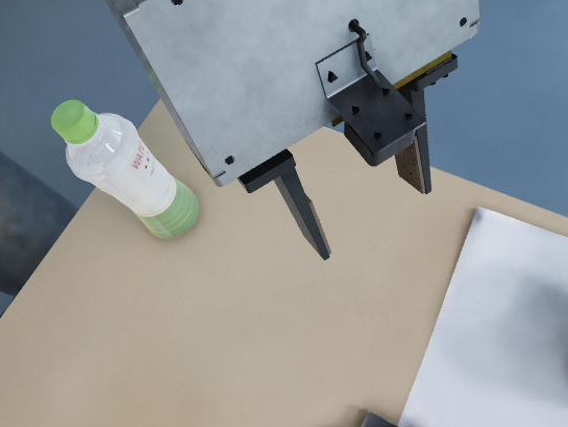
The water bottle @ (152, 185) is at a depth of 478 millimeters.
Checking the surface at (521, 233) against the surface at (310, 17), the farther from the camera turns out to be the surface at (521, 233).
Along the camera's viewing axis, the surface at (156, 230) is 541 millimeters out.
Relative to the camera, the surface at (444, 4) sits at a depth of 225 millimeters.
